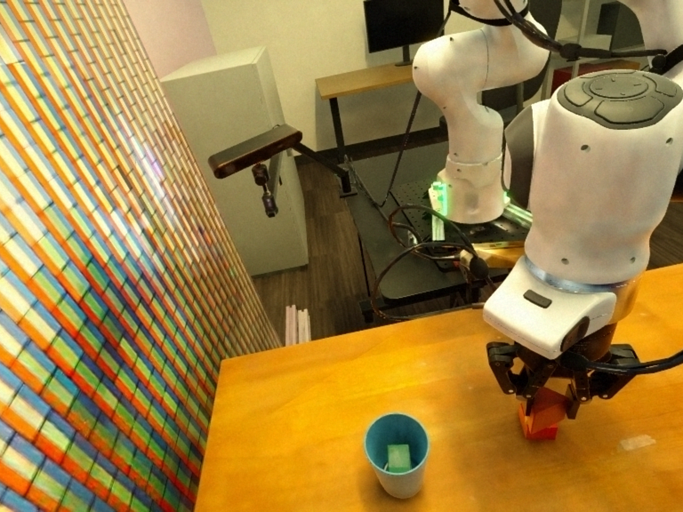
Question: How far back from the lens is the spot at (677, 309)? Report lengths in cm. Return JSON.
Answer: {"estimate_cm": 66}

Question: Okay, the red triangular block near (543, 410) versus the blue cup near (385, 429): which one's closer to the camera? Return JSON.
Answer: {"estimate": "red triangular block"}

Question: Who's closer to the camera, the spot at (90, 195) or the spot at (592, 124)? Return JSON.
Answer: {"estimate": "spot at (592, 124)"}

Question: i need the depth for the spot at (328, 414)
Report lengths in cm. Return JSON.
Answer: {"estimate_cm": 60}

